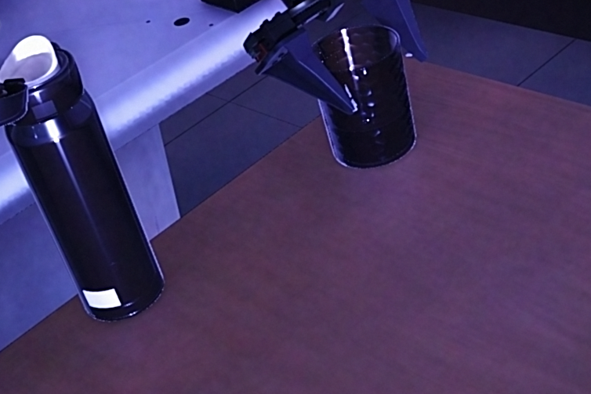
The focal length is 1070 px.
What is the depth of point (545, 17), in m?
2.579
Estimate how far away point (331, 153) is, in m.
0.945
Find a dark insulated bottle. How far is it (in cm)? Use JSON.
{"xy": [92, 235], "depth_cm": 77.8}
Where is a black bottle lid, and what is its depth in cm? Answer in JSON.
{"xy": [19, 85], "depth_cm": 70.0}
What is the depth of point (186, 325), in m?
0.805
